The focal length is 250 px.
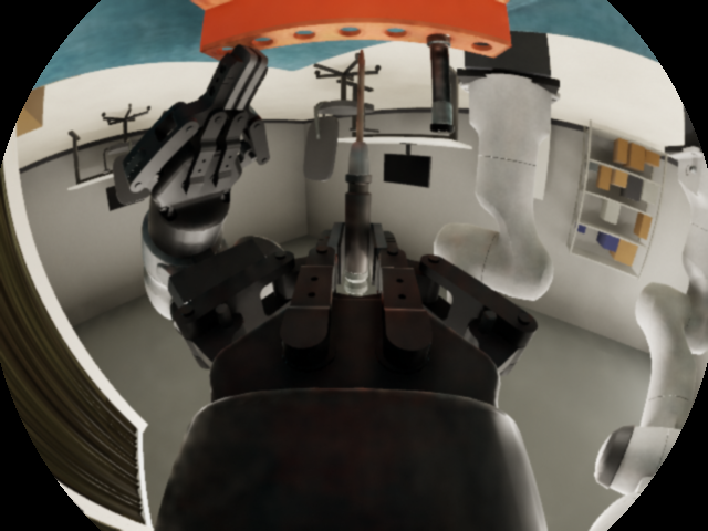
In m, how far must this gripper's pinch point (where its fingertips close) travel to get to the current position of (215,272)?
0.122

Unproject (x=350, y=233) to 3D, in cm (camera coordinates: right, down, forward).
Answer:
(-0.2, -1.8, 14.5)

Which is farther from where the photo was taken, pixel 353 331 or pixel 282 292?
pixel 282 292

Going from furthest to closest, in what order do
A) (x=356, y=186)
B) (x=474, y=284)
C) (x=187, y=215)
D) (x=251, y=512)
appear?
(x=187, y=215) → (x=356, y=186) → (x=474, y=284) → (x=251, y=512)

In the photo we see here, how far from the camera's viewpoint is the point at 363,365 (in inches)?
2.42

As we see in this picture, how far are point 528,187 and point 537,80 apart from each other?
18.0cm

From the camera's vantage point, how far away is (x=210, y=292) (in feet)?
0.276

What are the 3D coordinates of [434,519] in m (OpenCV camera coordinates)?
(0.007, 0.024, 0.014)

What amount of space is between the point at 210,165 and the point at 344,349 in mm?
164

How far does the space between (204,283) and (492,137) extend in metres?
0.433

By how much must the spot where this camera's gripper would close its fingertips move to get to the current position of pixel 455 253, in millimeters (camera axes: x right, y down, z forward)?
(188, -8, 297)

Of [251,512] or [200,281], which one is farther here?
[200,281]

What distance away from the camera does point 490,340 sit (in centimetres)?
7.6

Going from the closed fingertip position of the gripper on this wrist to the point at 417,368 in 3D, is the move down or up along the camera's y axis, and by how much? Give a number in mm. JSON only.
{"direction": "down", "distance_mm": 41}

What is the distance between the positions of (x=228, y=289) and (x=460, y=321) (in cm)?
9.1

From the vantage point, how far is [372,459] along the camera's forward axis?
0.020 meters

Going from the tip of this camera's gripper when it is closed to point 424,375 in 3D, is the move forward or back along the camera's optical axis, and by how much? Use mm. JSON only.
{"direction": "back", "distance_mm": 93}

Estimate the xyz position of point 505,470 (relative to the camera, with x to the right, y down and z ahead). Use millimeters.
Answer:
(19, 25, 20)

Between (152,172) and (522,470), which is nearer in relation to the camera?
(522,470)

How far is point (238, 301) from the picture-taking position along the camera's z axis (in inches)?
3.39

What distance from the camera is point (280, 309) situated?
109 mm

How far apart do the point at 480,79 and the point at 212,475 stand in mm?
480

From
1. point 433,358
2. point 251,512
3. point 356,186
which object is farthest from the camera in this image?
point 356,186

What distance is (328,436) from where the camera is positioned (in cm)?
2.2

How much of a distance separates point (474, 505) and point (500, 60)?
1.513ft

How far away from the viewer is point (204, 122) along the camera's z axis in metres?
0.118

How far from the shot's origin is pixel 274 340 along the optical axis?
0.068 meters
